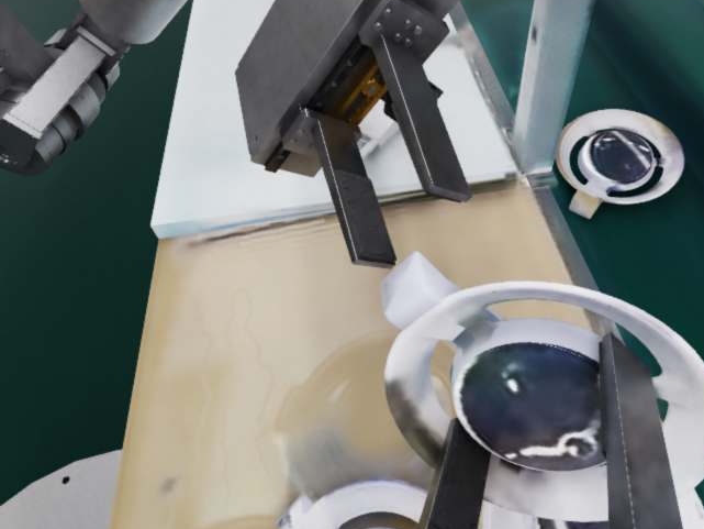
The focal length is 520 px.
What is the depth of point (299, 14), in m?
0.289
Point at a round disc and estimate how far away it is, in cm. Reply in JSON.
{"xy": [629, 152], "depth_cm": 57.1}
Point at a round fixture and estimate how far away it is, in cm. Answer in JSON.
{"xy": [523, 372], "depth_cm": 20.7}
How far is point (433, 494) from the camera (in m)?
0.213
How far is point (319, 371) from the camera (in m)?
0.429
